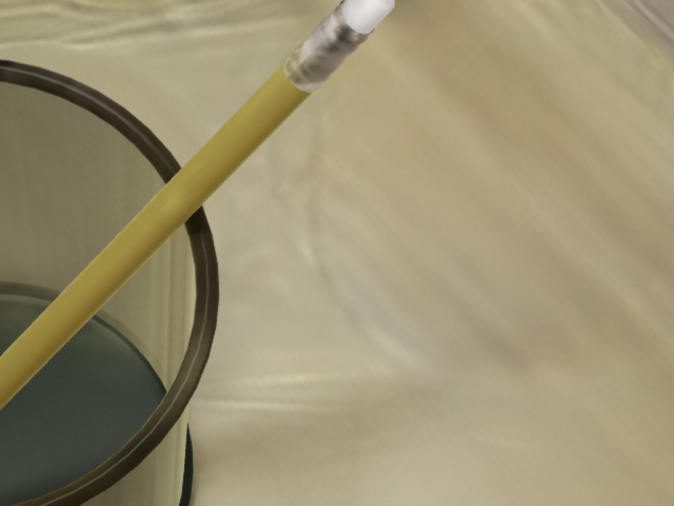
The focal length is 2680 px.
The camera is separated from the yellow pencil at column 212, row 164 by 18.4 inches.
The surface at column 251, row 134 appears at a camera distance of 18.1 inches.
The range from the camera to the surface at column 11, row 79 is 19.4 inches.
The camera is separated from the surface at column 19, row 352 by 19.8 inches.
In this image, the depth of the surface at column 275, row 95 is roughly 17.9 inches.
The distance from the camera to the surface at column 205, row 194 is 18.5 inches.
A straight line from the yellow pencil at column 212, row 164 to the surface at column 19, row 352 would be 2.5 inches long.
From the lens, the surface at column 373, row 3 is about 17.3 inches away.
